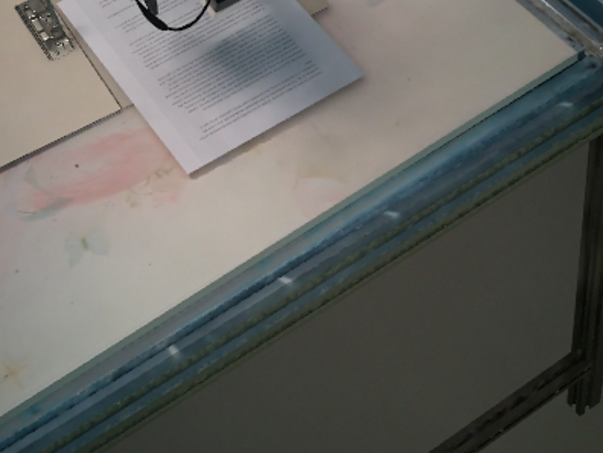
**Question:** how far apart the spot at (393,229) and the spot at (384,115)
Answer in cm.
**Answer:** 13cm

**Question:** What's the length of the vector from the spot at (76,156) to the spot at (446,153)? Answer in cm.
**Answer:** 37cm

**Question:** So how far away from us is the spot at (76,156) in this picture? Answer in cm.
**Answer:** 140cm

**Question:** Tell me the distance from the camera to the spot at (200,200). Answer in cm.
**Answer:** 135cm

**Question:** Please tell me the depth of the spot at (393,229) as seen from the camera. Answer in cm.
**Answer:** 133cm

